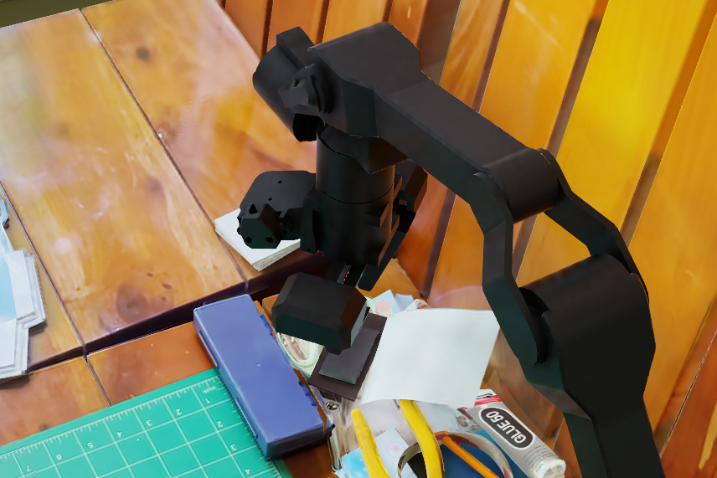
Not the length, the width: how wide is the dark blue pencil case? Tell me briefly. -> It measures about 5 centimeters.
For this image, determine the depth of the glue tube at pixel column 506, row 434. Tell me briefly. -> 136 centimeters, roughly.
